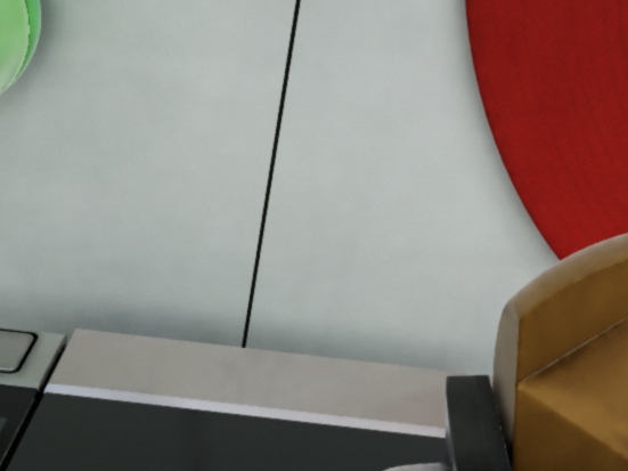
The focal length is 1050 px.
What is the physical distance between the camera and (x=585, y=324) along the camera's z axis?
0.133m

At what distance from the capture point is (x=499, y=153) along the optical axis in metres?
0.381

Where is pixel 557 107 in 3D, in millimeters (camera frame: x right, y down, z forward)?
(86, -45, 372)

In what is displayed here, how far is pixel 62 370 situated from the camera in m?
0.370

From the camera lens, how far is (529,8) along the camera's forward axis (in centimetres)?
35.7

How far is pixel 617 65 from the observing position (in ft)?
1.195

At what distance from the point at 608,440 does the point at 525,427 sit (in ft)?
0.038

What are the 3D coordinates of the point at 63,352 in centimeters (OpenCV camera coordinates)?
(-9.1, 4.3, 38.0)

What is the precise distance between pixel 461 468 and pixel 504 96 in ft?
0.833

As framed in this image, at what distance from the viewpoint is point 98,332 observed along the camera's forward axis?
0.395m

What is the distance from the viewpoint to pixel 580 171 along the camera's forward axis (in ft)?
1.252

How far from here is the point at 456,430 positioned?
0.479 ft

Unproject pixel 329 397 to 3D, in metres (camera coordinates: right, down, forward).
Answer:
(0.006, 0.058, 0.371)

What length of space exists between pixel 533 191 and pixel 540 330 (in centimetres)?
25.9

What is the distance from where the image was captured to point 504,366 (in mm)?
149

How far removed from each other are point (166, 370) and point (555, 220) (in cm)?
15.4

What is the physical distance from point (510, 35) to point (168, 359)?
0.168 meters

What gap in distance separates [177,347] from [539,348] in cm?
26.9
